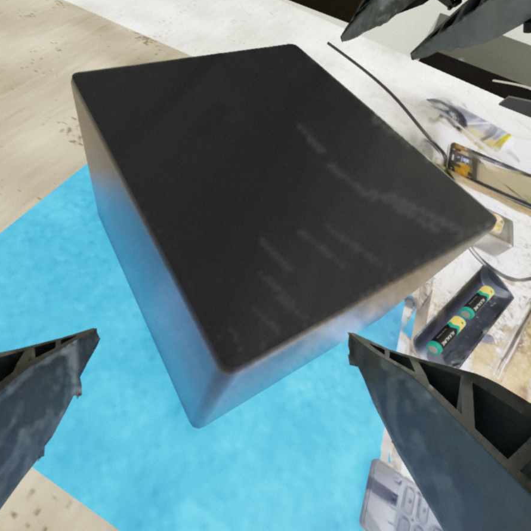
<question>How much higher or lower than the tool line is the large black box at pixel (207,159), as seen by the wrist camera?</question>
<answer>Up: 6.7 cm.</answer>
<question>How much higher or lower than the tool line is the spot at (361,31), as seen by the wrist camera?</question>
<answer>Up: 17.5 cm.</answer>
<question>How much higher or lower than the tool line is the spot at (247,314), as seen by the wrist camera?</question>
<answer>Up: 0.9 cm.</answer>
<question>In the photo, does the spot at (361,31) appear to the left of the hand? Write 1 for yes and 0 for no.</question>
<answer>0</answer>
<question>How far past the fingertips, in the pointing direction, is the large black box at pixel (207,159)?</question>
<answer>6.8 cm.</answer>
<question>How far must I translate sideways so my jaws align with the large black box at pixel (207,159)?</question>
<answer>Left: 0.9 cm.</answer>
